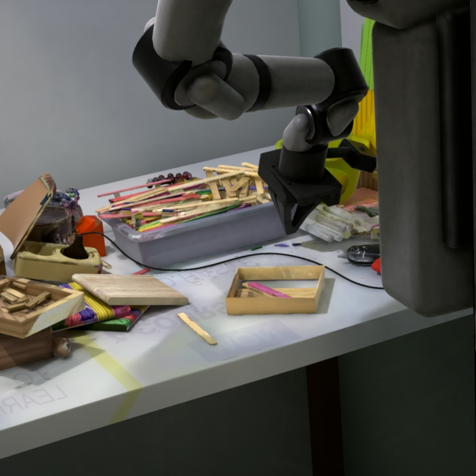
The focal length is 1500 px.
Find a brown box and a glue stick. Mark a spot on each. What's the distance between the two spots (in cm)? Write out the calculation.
Brown box: pixel (34, 305), depth ≈ 167.0 cm
Glue stick: pixel (328, 224), depth ≈ 197.6 cm
Offset in the image plane ≈ 35.9 cm
Depth offset = 197.6 − 167.0 = 30.6 cm
Distance = √(offset in the image plane² + depth offset²) = √(35.9² + 30.6²) = 47.2 cm
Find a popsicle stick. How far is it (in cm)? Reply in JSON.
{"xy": [164, 188], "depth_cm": 197.4}
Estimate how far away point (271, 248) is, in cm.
195.2
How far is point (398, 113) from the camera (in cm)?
137.2
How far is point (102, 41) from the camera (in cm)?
220.5
